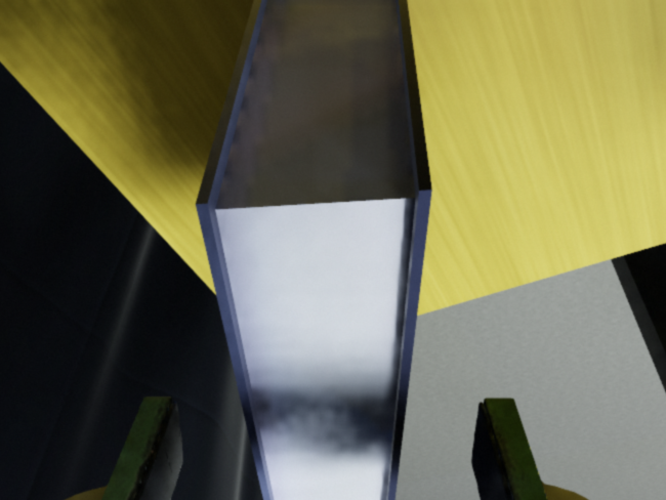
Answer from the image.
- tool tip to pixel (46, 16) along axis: 21.7 cm
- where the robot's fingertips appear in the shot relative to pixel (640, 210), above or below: below
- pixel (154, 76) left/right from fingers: left: 10.1 cm
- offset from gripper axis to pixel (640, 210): right: 20.3 cm, down: 4.5 cm
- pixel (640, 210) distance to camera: 39.7 cm
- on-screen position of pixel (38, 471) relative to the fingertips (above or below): below
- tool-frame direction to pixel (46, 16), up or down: up
